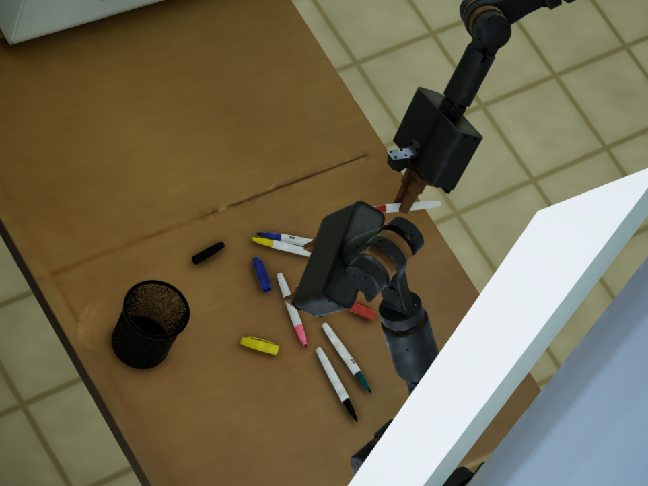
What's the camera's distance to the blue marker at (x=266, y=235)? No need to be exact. 3.4 m
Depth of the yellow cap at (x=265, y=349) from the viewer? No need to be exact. 3.3 m
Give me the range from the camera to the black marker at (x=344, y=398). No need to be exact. 3.3 m
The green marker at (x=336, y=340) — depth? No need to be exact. 3.3 m
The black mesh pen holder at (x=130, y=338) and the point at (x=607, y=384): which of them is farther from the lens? the black mesh pen holder at (x=130, y=338)
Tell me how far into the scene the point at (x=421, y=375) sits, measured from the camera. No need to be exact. 3.0 m
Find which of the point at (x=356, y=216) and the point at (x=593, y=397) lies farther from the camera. the point at (x=356, y=216)
